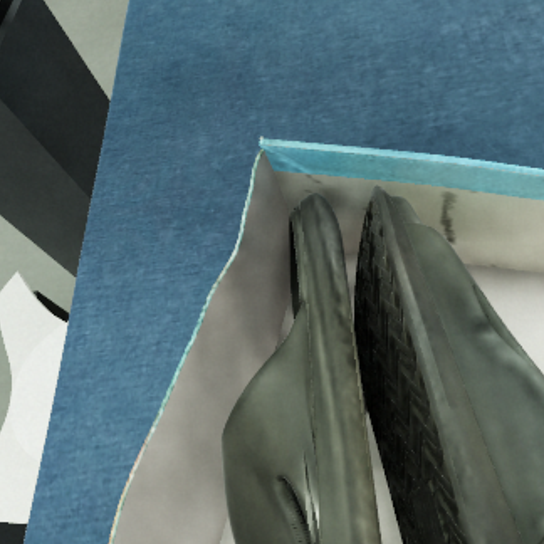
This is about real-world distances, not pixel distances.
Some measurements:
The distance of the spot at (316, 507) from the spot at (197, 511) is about 93 millimetres.
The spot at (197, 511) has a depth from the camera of 241 millimetres.
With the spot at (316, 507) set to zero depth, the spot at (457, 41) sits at 247 millimetres.
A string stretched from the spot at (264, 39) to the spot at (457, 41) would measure 163 millimetres.
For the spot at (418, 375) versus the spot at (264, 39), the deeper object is the spot at (264, 39).
